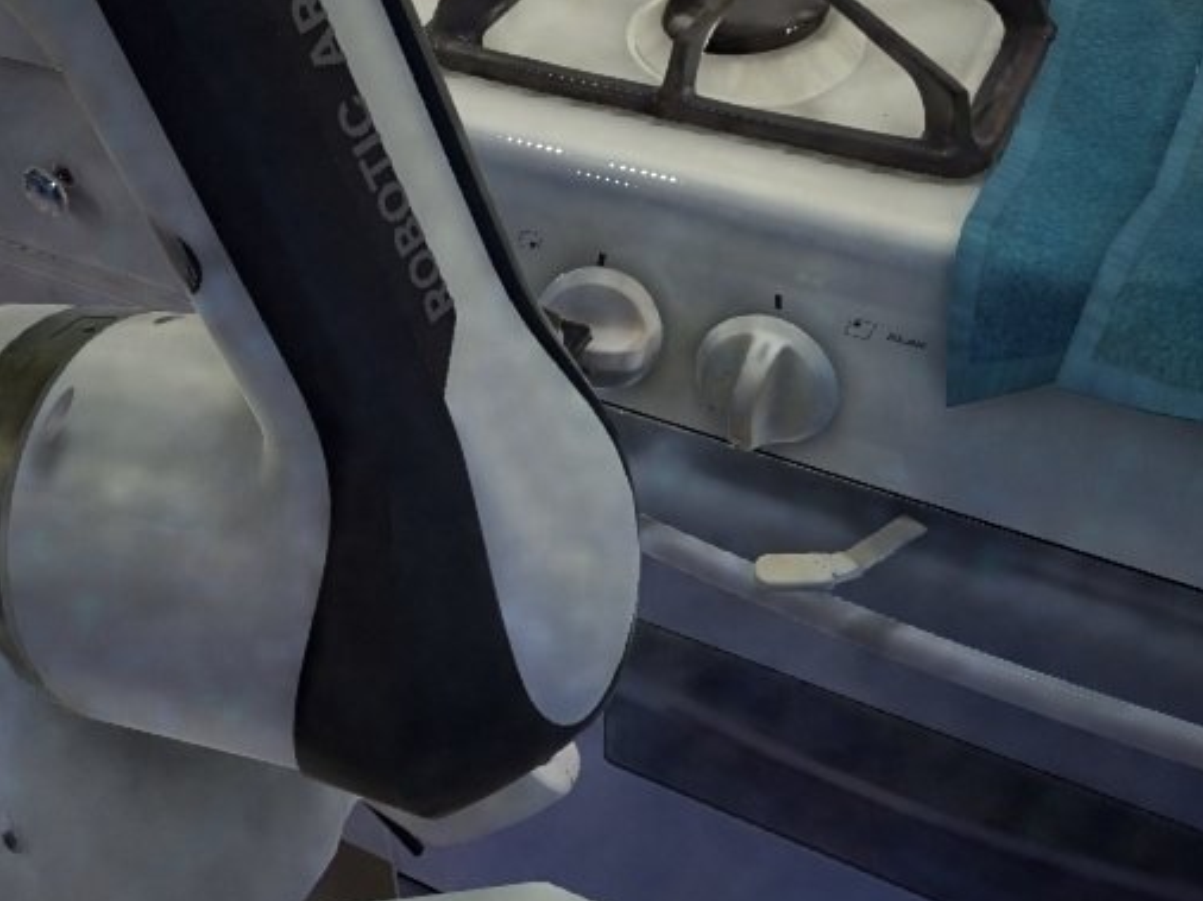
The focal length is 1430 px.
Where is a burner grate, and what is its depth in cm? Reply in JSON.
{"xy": [964, 143], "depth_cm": 55.6}
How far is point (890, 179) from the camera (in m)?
0.56
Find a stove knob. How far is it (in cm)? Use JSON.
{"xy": [792, 400], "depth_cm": 56.6}
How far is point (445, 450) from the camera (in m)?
0.24
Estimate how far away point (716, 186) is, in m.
0.56
